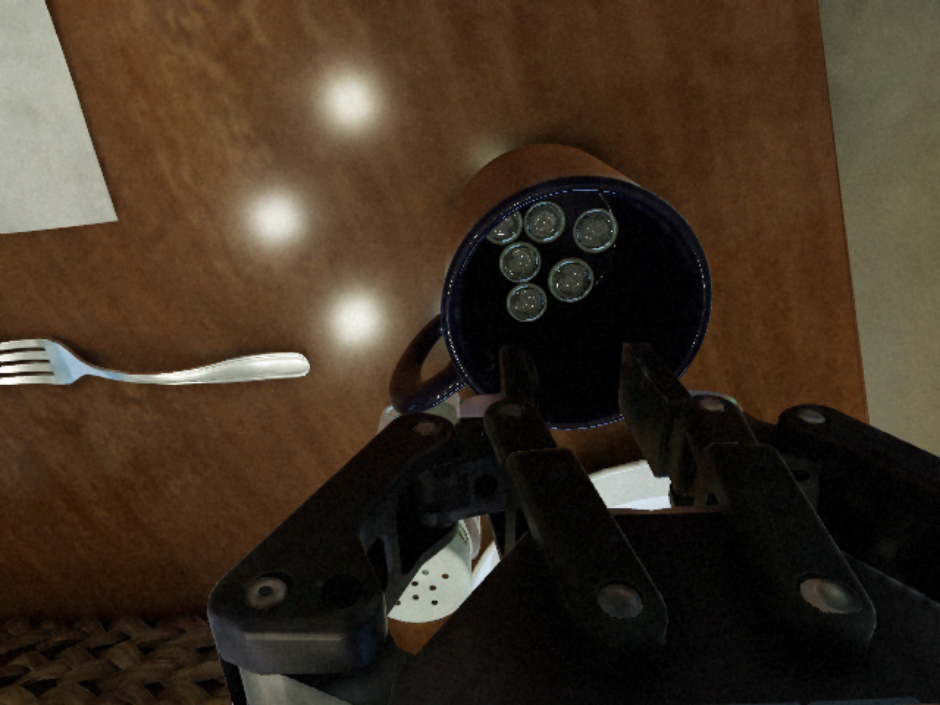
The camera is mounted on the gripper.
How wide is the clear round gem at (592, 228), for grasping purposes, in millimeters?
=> 19 millimeters.
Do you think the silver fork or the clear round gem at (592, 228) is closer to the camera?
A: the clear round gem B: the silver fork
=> A
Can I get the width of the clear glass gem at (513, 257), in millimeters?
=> 18 millimeters.
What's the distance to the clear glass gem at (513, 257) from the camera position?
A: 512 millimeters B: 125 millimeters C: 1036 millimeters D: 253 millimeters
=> D
